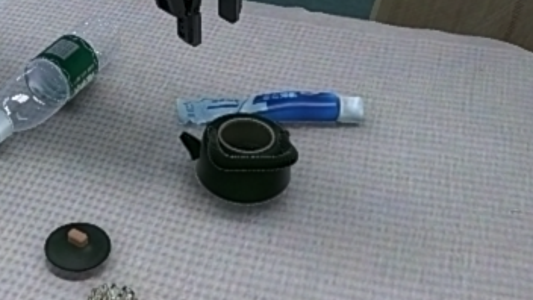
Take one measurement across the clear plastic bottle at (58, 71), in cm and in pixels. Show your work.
Real size ≈ 6.2 cm
Edge pixels: (41, 51), (77, 93)
Apparent size = √((77 - 41)² + (93 - 51)²) = 55 px
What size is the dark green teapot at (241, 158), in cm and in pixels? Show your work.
Real size ≈ 10.0 cm
Edge pixels: (198, 178), (289, 138)
Apparent size = √((289 - 198)² + (178 - 138)²) = 99 px
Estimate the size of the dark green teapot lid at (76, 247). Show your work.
Real size ≈ 6.2 cm
Edge pixels: (43, 247), (112, 247)
Apparent size = 112 - 43 = 69 px
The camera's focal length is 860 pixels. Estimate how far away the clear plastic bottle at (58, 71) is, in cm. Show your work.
Distance from the camera = focal length × real size / apparent size = 860 × 6.2 / 55 = 96.9 cm
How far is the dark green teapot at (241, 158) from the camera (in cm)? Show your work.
Distance from the camera = focal length × real size / apparent size = 860 × 10.0 / 99 = 86.9 cm
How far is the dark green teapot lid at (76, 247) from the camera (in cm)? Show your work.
Distance from the camera = focal length × real size / apparent size = 860 × 6.2 / 69 = 77.3 cm
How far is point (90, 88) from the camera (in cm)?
102.6
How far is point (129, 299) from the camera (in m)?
0.707
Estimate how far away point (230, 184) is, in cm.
84.1
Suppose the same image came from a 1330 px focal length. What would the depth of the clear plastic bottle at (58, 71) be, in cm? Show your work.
Distance from the camera = focal length × real size / apparent size = 1330 × 6.2 / 55 = 149.9 cm
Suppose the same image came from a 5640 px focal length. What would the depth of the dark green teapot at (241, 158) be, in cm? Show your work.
Distance from the camera = focal length × real size / apparent size = 5640 × 10.0 / 99 = 569.7 cm
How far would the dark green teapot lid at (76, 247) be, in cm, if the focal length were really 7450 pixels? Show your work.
Distance from the camera = focal length × real size / apparent size = 7450 × 6.2 / 69 = 669.4 cm
